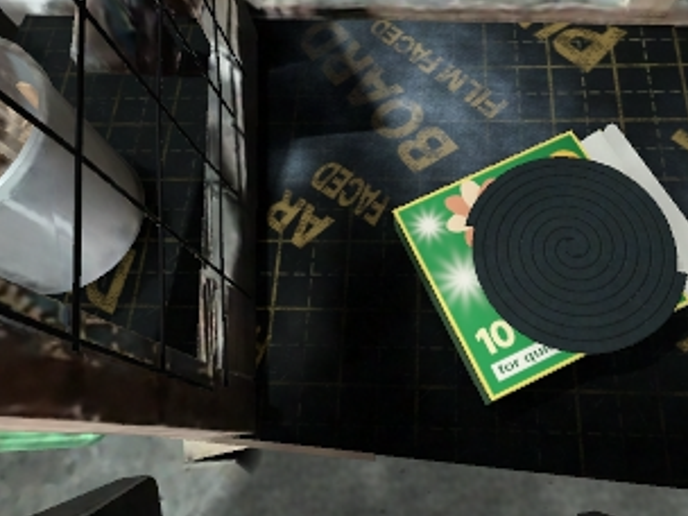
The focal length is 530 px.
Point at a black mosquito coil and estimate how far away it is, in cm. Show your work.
Position in the image: (546, 229)
Opposite edges: (540, 158), (608, 352)
Apparent span = √((608 - 540)² + (352 - 158)²) = 206 px
Actual span ≈ 13.0 cm
Distance from the camera = focal length · actual span / apparent span = 530 · 13.0 / 206 = 33.4 cm
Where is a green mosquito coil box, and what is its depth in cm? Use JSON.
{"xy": [514, 363], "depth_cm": 31.0}
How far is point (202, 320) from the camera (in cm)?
32.3
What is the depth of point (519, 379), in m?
0.306
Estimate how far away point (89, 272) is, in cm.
37.0
